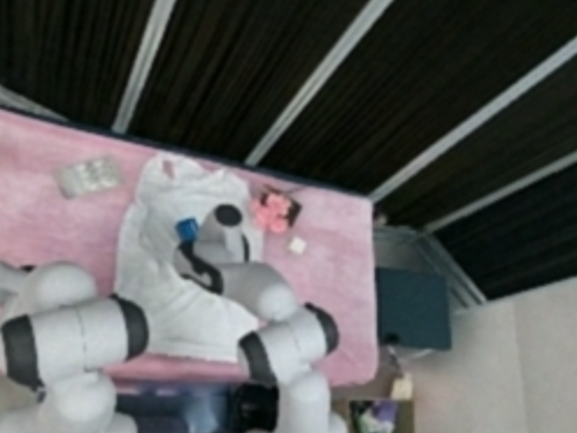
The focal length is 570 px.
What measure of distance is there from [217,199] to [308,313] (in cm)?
78.8

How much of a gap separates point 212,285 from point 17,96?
148.6cm

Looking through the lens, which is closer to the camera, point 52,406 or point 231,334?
point 52,406

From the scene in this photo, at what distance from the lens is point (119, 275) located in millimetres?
1697

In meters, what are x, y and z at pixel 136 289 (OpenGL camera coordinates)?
(-0.423, -0.211, -1.701)

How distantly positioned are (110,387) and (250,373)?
10.49 inches

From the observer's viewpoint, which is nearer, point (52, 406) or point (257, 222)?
point (52, 406)

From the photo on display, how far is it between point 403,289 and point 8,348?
172.3 cm

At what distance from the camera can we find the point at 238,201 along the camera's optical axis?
1927 mm

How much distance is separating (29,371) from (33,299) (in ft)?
0.464

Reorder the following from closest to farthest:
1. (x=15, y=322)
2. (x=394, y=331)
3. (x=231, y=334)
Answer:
(x=15, y=322), (x=231, y=334), (x=394, y=331)

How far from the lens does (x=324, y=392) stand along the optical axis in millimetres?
1154

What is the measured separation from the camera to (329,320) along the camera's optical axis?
1.199 metres

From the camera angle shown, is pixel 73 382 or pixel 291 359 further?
pixel 291 359

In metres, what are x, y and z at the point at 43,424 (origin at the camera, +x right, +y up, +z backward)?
(-0.407, -0.353, -1.025)

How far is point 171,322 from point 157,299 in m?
0.078

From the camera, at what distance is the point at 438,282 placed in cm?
246.4

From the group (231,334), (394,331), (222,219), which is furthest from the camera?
(394,331)

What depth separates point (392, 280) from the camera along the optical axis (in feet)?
7.787

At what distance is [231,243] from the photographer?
1483mm

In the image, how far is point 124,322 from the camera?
3.226 feet

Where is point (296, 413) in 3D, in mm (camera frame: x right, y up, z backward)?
(16, -404, -1155)

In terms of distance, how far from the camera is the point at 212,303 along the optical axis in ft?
5.788
